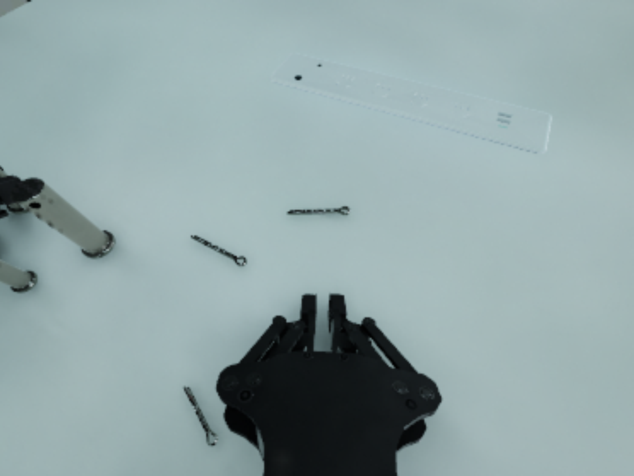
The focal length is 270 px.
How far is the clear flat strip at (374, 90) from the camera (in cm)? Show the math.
Physical size ≈ 28.9 cm
Edge pixels: (278, 67), (548, 134)
Apparent size = √((548 - 278)² + (134 - 67)²) = 278 px
Distance from the camera = focal length · physical size / apparent size = 270 · 28.9 / 278 = 28.1 cm
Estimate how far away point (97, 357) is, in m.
0.184
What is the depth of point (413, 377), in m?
0.115
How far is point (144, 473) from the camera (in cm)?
15.5
